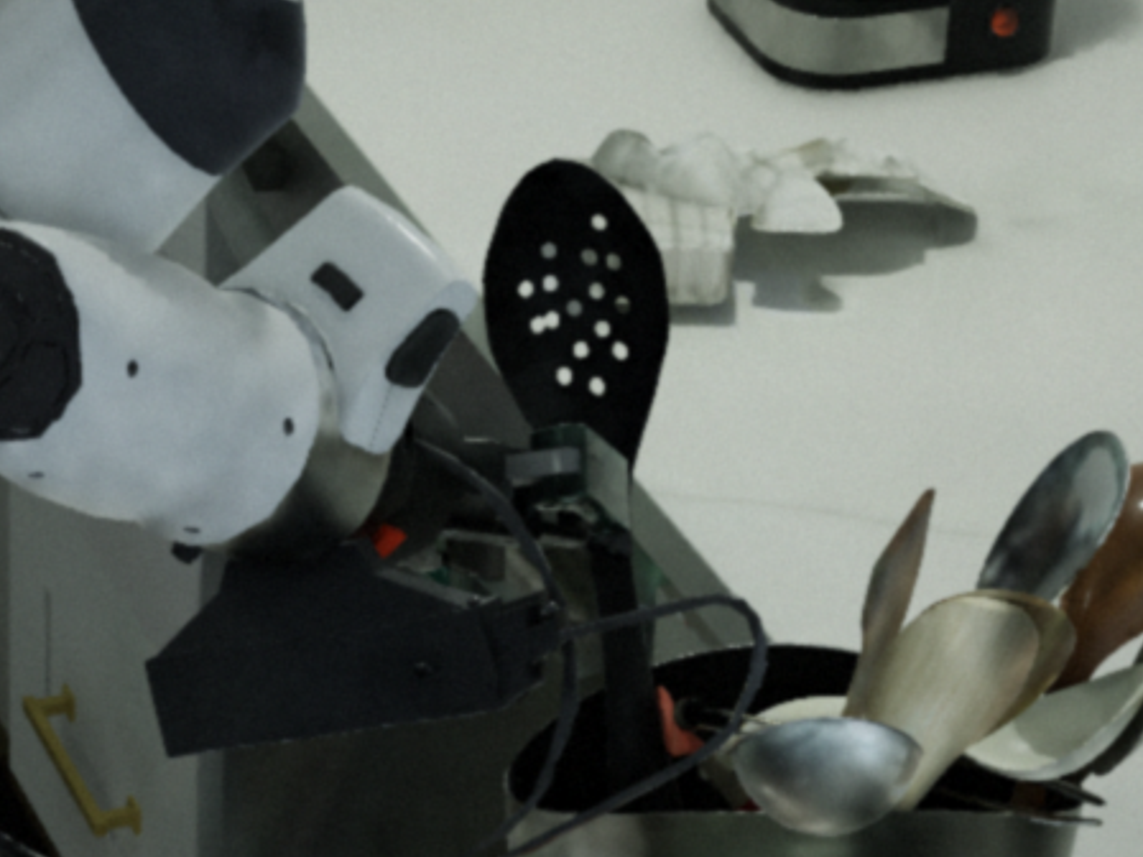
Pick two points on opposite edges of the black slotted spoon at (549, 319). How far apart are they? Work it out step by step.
Actual size ≈ 7.0 cm
Edge pixels: (484, 304), (665, 348)
Size in the image = √((665 − 484)² + (348 − 304)²) = 186 px
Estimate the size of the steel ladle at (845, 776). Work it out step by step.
Actual size ≈ 6.1 cm
Edge pixels: (737, 776), (913, 776)
Size in the image = 913 − 737 = 176 px
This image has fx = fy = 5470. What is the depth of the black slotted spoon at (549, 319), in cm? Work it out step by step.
Distance = focal length × actual size / size in the image = 5470 × 7.0 / 186 = 205.9 cm
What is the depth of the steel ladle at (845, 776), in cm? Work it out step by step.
Distance = focal length × actual size / size in the image = 5470 × 6.1 / 176 = 189.6 cm
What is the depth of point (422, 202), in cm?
271.8
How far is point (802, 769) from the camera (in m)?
1.875
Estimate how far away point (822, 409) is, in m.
2.561
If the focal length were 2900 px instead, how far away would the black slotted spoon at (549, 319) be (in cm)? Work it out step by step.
Distance = focal length × actual size / size in the image = 2900 × 7.0 / 186 = 109.1 cm
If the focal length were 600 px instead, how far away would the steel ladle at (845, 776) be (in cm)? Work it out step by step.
Distance = focal length × actual size / size in the image = 600 × 6.1 / 176 = 20.8 cm
